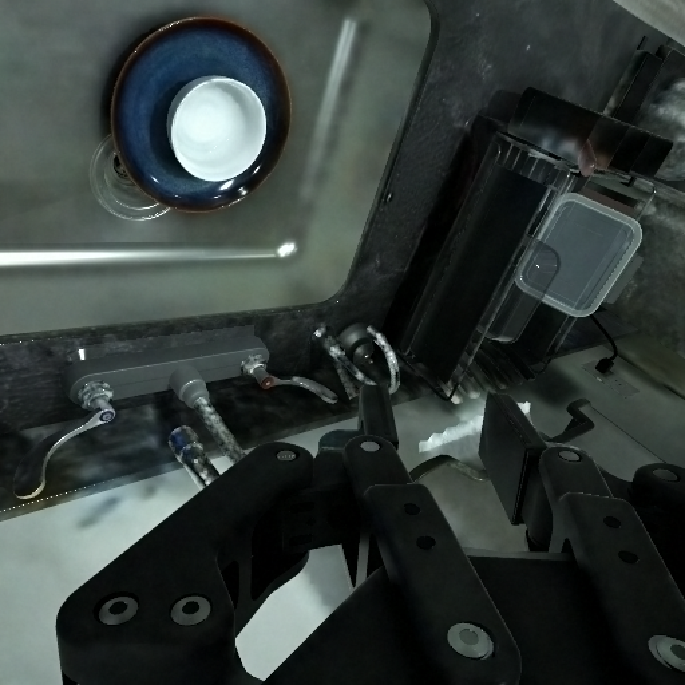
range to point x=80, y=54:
54.7 centimetres.
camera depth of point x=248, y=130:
66.9 centimetres.
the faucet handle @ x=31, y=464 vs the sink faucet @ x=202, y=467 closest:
The sink faucet.
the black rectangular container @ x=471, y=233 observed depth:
75.0 centimetres.
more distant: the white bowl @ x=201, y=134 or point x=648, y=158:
Point x=648, y=158.
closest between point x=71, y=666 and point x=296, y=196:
Point x=71, y=666.
